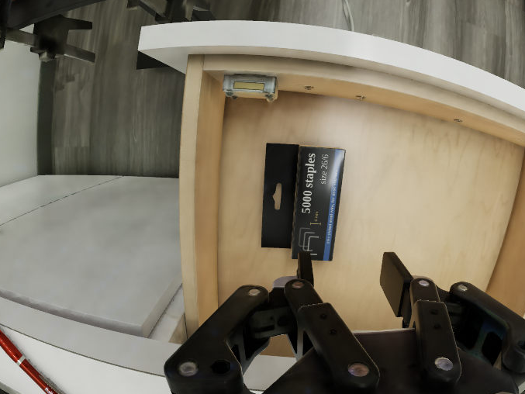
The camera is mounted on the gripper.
To line up with the black box seen at 312,228, the gripper must shift left.
The distance from the fingertips to the spot at pixel 419,121 is 19.5 centimetres.
The side of the gripper that the spot at pixel 309,128 is on is the left.
For the fingertips to be even with the black box seen at 312,228, the arm must advance 10.6 centimetres.
